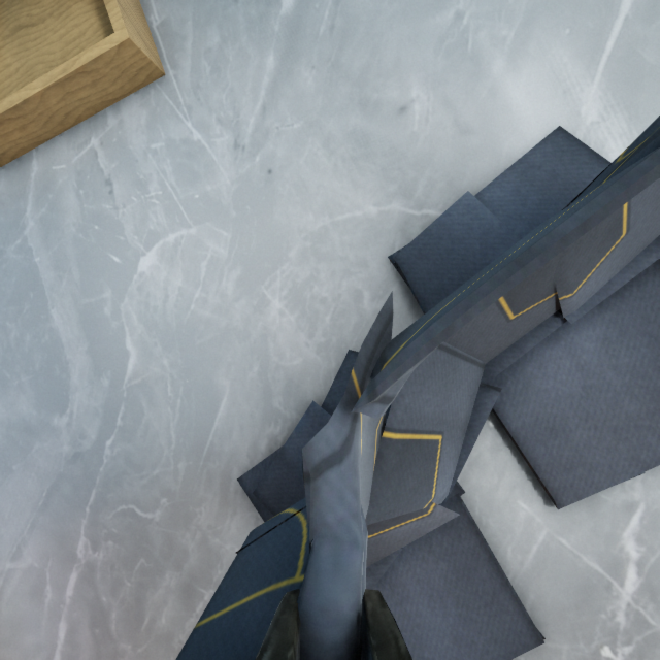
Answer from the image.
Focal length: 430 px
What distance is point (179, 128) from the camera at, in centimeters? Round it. Approx. 30 centimeters.
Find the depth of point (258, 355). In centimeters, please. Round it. Approx. 29 centimeters.
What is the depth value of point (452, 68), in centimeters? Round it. Approx. 26 centimeters.
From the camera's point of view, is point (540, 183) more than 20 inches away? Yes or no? No.
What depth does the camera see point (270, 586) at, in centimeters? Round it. Approx. 15 centimeters.
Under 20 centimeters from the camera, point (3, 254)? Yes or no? No.
